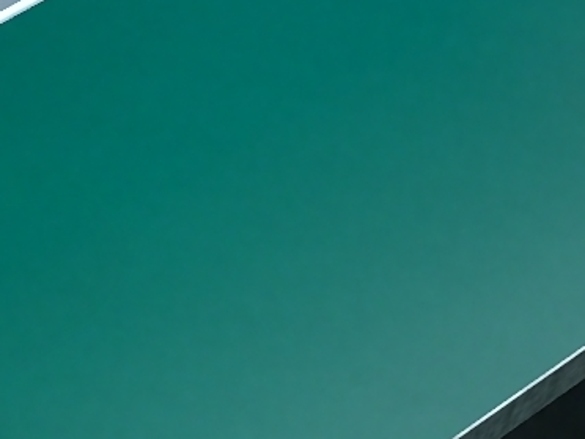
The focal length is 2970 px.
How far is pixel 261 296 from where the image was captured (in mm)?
1425

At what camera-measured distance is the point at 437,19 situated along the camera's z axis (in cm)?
156.8

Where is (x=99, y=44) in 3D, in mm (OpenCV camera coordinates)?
(-99, -90, 1533)

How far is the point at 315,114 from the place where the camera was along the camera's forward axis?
151.2cm

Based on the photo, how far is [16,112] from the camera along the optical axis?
149.4 cm

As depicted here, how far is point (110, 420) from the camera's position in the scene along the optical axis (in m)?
1.36

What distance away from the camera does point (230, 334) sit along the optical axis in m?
1.41

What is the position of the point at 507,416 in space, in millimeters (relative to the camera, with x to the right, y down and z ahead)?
(100, 92, 1403)

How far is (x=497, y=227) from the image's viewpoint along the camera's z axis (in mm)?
1470

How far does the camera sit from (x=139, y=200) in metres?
1.46

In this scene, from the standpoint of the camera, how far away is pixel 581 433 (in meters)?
2.33

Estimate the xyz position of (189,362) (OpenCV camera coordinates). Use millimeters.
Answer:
(-48, 67, 1393)
